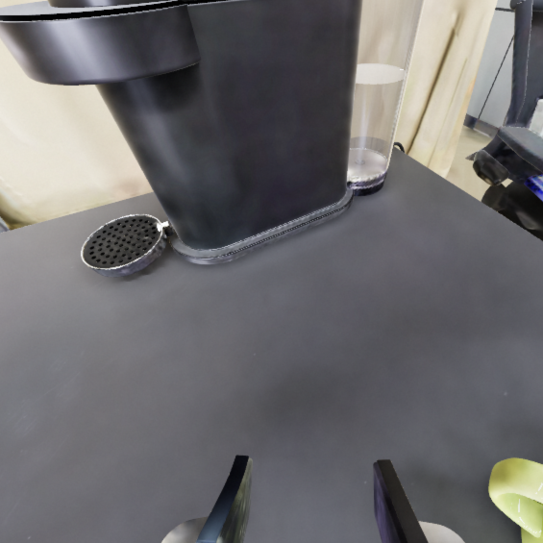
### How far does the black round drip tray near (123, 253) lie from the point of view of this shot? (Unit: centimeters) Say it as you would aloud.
thirty-three centimetres

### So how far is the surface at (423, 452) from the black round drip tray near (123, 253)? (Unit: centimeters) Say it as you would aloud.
thirty-five centimetres

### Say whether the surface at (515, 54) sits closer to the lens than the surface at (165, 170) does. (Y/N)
N

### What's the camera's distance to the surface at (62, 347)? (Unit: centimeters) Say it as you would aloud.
thirty centimetres

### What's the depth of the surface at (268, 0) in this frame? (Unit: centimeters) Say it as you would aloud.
nineteen centimetres

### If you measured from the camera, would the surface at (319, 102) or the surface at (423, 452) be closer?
the surface at (423, 452)

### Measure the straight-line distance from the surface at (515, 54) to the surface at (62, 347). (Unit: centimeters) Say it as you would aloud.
one hundred eleven centimetres

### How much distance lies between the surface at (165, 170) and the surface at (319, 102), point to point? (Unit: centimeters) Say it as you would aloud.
sixteen centimetres

